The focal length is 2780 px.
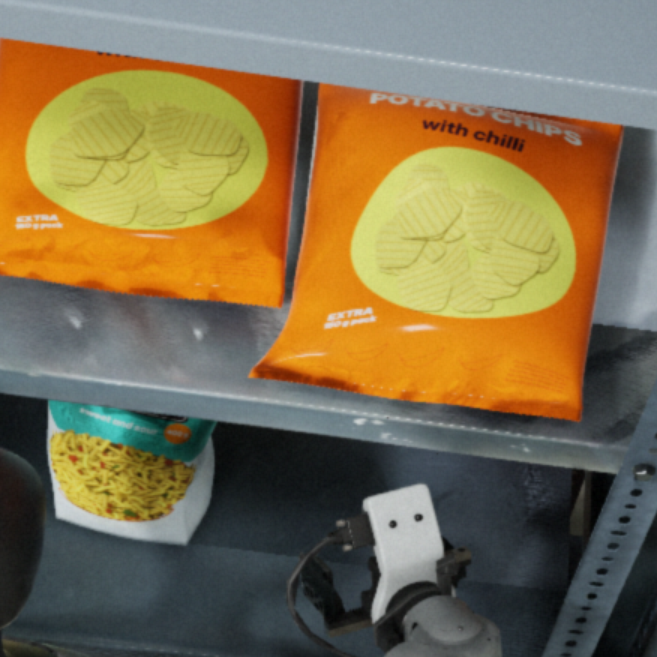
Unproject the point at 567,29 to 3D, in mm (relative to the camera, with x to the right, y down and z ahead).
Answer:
(136, -171, 1592)

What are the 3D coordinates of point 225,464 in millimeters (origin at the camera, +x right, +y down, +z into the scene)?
(-85, 112, 2291)

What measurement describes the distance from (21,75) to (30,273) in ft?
0.492

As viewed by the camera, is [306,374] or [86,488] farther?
[86,488]

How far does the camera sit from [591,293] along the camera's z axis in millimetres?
1906

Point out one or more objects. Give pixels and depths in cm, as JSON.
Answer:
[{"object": "grey steel rack", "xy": [642, 437], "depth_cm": 187.3}]

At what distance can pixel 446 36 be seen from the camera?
157.8 cm

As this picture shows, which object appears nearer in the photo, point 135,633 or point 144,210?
point 144,210

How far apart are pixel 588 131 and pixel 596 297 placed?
13.5 centimetres

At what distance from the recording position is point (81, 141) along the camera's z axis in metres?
1.901

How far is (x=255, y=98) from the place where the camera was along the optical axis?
1948 millimetres

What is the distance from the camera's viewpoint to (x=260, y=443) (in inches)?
90.80

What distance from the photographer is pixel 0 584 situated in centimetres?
175.7

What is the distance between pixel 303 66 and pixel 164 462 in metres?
0.640

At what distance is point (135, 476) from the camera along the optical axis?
2.171 meters

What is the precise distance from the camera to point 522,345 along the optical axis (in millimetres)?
1856

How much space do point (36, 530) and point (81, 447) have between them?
37.3cm

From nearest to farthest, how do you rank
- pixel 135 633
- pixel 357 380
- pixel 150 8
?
pixel 150 8
pixel 357 380
pixel 135 633
